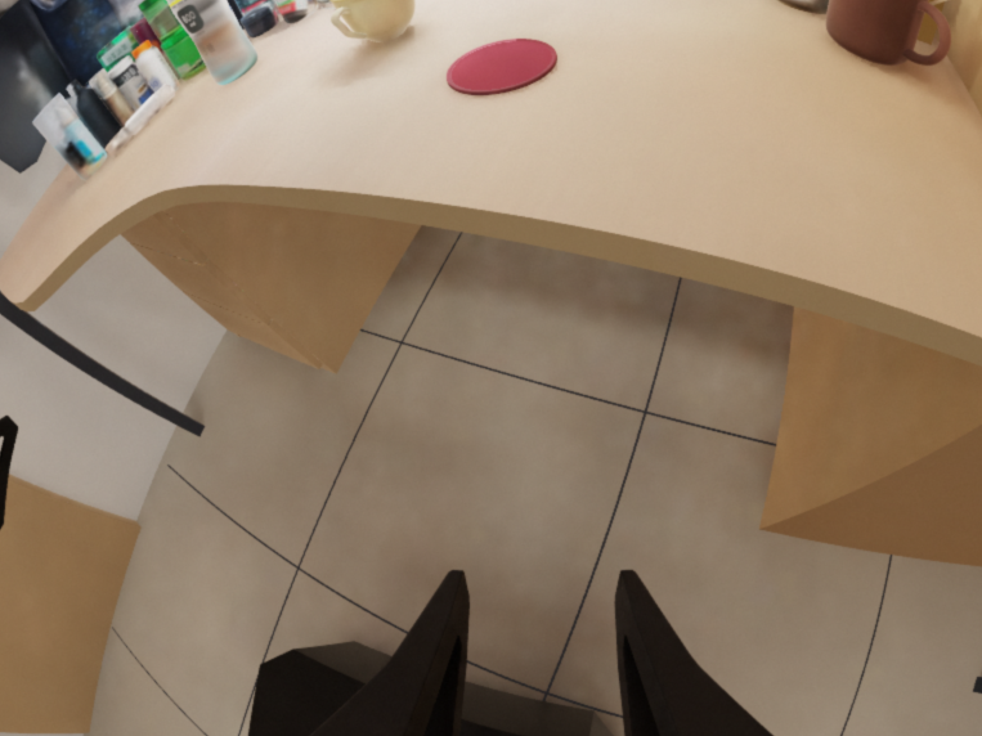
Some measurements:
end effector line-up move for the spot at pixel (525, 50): left by 1.5 cm and up by 15.8 cm
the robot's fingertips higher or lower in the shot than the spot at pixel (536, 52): lower
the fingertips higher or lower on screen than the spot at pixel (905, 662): higher
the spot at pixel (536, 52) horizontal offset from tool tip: left by 0.6 cm
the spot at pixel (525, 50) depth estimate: 35.5 cm
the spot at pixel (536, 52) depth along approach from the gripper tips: 35.4 cm
